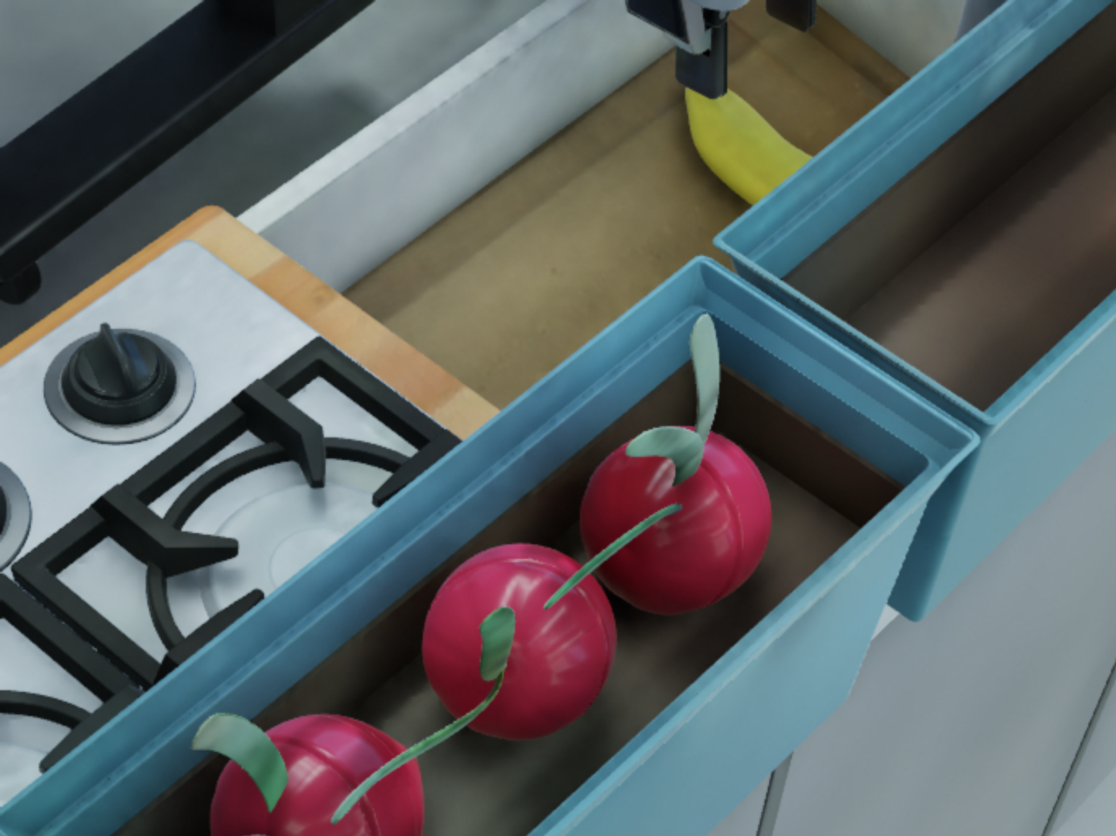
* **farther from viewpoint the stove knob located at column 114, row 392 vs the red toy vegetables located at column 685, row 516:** the stove knob
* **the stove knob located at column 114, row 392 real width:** 3.5 centimetres
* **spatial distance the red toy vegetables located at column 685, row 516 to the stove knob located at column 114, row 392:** 26.7 centimetres
